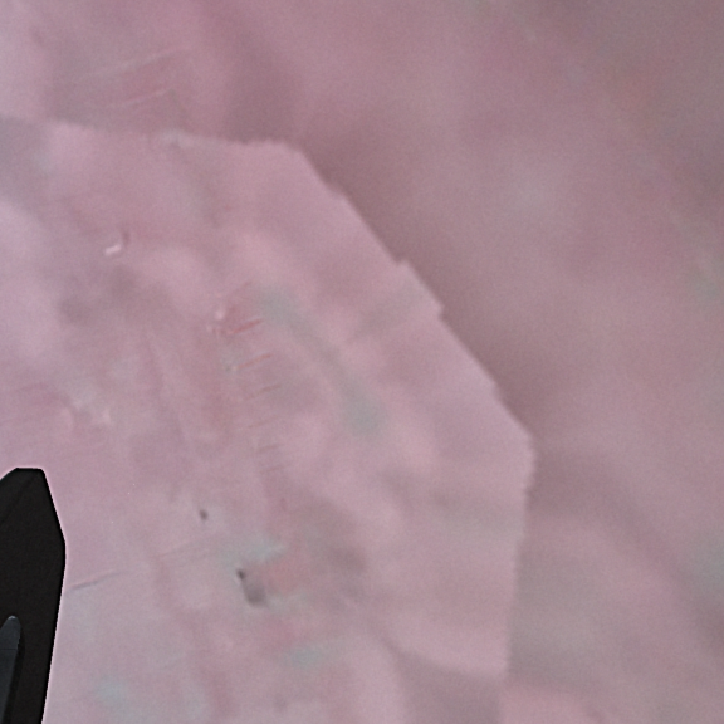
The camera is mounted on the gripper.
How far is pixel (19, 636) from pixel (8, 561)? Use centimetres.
about 0.9 cm

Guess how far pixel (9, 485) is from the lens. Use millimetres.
about 115 mm

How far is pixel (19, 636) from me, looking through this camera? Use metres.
about 0.115 m

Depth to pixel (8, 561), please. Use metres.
about 0.110 m

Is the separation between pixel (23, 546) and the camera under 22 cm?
yep

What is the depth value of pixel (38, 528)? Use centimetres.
about 11.9 cm

